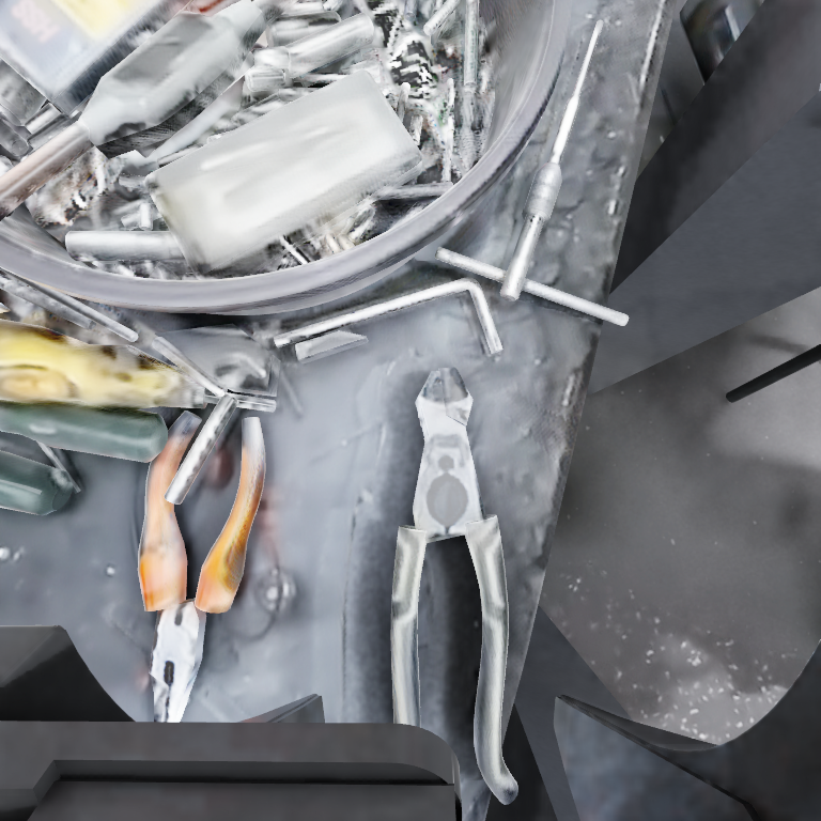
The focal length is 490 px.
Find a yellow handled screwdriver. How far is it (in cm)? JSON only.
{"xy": [46, 362], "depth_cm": 19.9}
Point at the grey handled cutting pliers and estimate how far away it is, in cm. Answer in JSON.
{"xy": [454, 513], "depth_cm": 21.8}
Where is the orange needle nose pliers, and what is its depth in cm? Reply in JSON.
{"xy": [170, 706], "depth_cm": 22.0}
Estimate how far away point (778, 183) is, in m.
0.321
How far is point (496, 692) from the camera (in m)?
0.208
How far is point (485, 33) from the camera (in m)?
0.242
